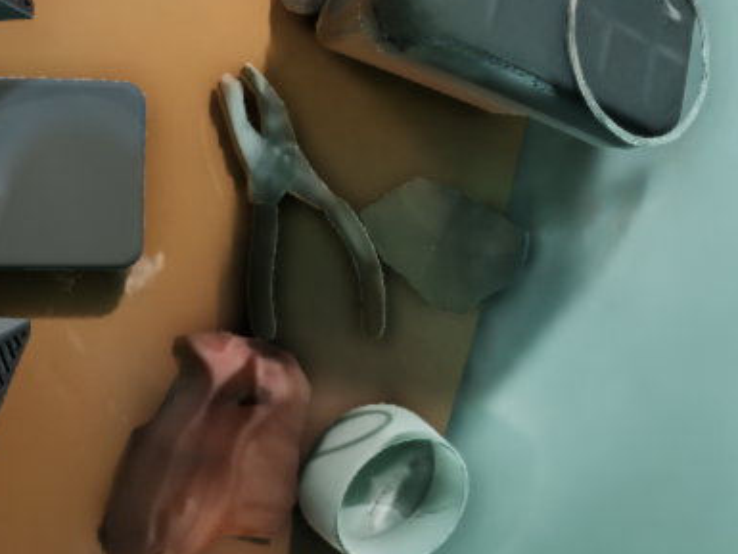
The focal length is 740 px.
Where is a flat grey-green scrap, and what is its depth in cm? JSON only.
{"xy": [420, 215], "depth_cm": 28.7}
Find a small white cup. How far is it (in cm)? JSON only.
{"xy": [413, 507], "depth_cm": 29.4}
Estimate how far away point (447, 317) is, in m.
0.296
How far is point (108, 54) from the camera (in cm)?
24.8
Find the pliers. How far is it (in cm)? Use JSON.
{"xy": [271, 171], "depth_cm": 25.9}
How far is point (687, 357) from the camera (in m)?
0.204
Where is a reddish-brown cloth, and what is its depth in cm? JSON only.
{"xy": [230, 397], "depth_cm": 25.6}
